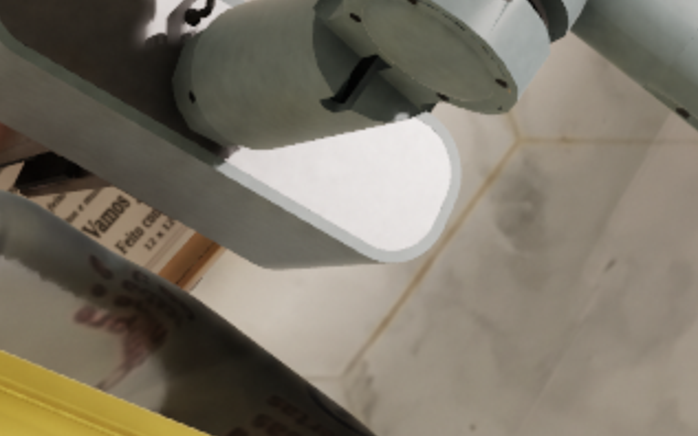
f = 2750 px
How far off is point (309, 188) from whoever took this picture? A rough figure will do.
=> Approximately 32 in.
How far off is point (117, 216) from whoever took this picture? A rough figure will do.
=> Approximately 39 in.
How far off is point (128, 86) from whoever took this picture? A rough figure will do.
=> Approximately 31 in.
